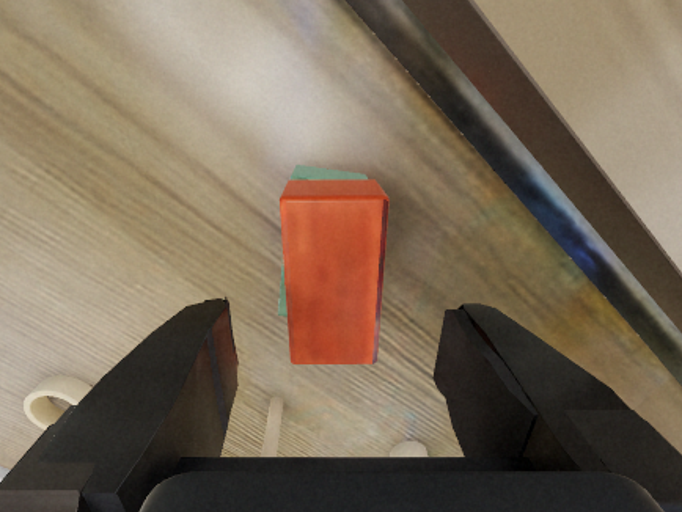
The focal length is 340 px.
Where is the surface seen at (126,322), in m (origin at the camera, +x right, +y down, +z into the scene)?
(-0.136, 0.043, 0.206)

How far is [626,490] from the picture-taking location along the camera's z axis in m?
0.016

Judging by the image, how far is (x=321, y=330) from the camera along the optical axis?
11.1cm

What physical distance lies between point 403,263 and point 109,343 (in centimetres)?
19.5

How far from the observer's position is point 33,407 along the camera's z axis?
214 millimetres

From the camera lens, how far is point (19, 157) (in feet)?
0.543

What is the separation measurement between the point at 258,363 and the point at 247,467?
7.33 inches

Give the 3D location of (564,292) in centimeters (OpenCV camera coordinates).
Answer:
(13.8, 2.4, 21.5)

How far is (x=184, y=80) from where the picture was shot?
0.517 ft

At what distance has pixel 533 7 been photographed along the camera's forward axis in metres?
0.040

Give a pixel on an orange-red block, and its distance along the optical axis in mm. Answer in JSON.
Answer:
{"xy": [351, 277], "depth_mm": 103}

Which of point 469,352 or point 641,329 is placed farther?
point 641,329

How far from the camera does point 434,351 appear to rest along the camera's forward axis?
8.97 inches

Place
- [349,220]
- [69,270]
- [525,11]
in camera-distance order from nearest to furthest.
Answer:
[525,11] < [349,220] < [69,270]

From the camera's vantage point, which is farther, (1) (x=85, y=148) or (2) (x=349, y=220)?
(1) (x=85, y=148)

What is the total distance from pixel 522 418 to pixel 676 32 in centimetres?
5.3

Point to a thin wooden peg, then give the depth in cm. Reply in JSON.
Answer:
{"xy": [275, 418], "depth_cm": 21.9}

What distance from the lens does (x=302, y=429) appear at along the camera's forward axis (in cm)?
25.1

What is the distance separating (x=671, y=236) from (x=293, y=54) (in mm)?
154
